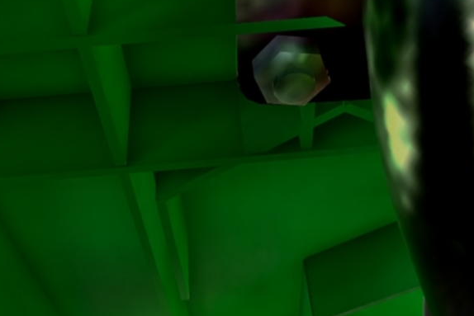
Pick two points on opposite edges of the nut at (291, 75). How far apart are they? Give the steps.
True span ~ 1.4 cm
Endpoints: (276, 35), (302, 104)
Span in the image = sqrt((302 - 276)**2 + (104 - 35)**2) = 74 px
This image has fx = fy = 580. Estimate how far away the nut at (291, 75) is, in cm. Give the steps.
Depth = focal length * true span / span in the image = 580 * 1.4 / 74 = 11.0 cm
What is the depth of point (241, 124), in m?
0.136
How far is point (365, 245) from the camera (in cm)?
20.5
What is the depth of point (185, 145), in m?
0.132
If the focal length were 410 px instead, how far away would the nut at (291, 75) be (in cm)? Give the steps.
Depth = focal length * true span / span in the image = 410 * 1.4 / 74 = 7.8 cm
